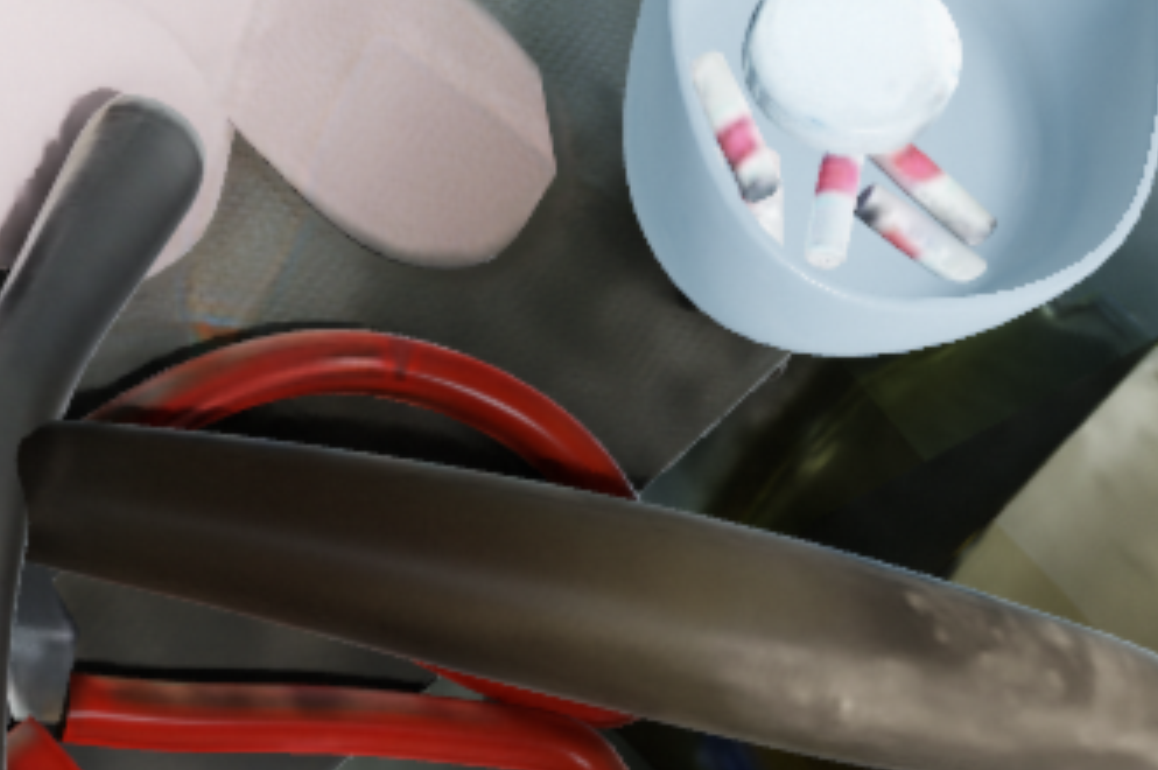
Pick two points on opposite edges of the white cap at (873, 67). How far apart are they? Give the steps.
Actual size ≈ 3.9 cm
Opposite edges: (755, 8), (947, 104)
Size in the image = √((947 - 755)² + (104 - 8)²) = 215 px
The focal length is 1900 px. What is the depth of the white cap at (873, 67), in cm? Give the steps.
Depth = focal length · actual size / size in the image = 1900 · 3.9 / 215 = 34.5 cm
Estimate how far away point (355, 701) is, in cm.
28.6
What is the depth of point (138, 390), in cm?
28.9
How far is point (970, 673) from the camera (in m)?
0.28
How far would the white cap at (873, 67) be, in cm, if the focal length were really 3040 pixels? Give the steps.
Depth = focal length · actual size / size in the image = 3040 · 3.9 / 215 = 55.1 cm
